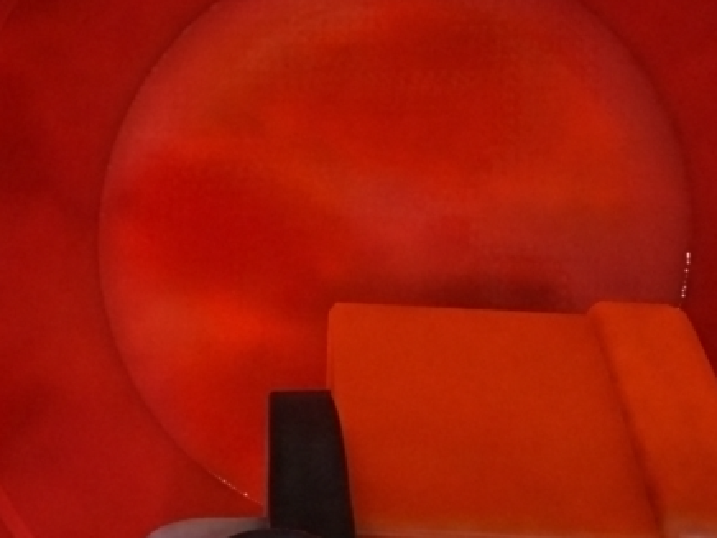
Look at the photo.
Need to know if the spot at (652, 390) is further from the camera than the spot at (605, 295).
No.
how far away is the spot at (37, 436) from the camera in this shot
No need to be exact.
Estimated at 23 centimetres.
Estimate the distance from the camera to the spot at (257, 497). No need to be exact.
It's 26 centimetres away.
